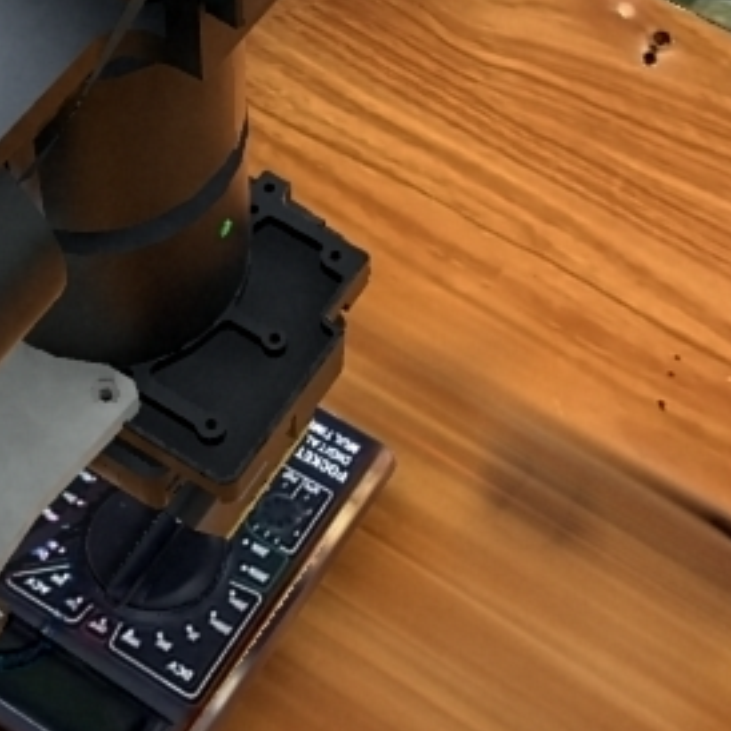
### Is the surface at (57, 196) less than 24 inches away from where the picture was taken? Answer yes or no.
Yes.

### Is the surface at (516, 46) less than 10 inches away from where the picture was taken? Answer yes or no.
No.

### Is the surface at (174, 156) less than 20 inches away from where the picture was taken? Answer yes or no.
Yes.

